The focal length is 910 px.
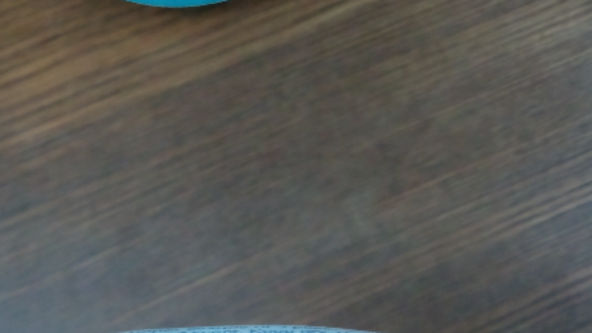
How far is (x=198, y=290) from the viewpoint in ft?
0.694

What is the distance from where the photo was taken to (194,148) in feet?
0.712

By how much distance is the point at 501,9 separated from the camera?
0.227m

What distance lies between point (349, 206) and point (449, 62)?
44 millimetres

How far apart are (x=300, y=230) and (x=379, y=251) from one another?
0.064 feet

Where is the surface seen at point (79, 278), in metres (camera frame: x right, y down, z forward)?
(-0.050, 0.026, 0.211)

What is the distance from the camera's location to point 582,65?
226 mm

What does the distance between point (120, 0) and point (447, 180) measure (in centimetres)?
9.1

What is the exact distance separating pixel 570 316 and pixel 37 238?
0.126 metres

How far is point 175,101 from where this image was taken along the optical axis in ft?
0.718

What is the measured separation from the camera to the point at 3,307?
20.9 cm

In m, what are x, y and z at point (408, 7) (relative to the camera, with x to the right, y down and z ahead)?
(0.028, -0.040, 0.226)

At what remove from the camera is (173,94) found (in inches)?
8.63

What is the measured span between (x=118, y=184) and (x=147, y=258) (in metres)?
0.019

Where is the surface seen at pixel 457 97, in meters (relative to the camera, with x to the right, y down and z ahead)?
(0.040, -0.017, 0.223)

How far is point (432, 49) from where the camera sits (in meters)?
0.225

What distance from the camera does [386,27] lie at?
0.738 ft

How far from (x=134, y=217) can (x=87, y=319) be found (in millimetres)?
25
